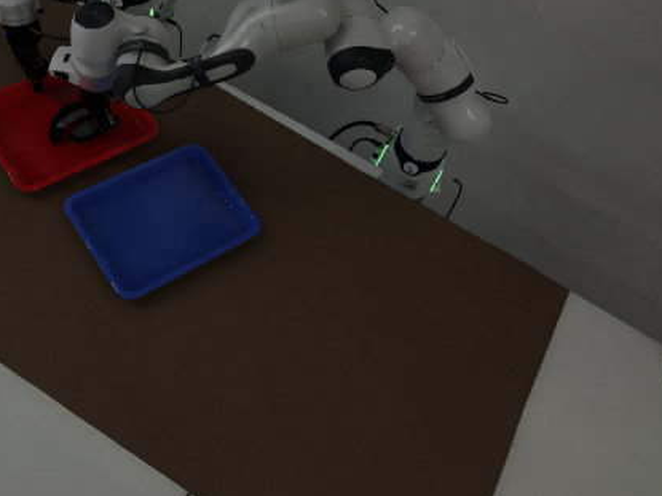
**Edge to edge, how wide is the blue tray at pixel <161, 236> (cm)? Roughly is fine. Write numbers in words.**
Thirty-three centimetres.

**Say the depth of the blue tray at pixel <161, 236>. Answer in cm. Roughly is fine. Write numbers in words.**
One hundred fifty-seven centimetres.

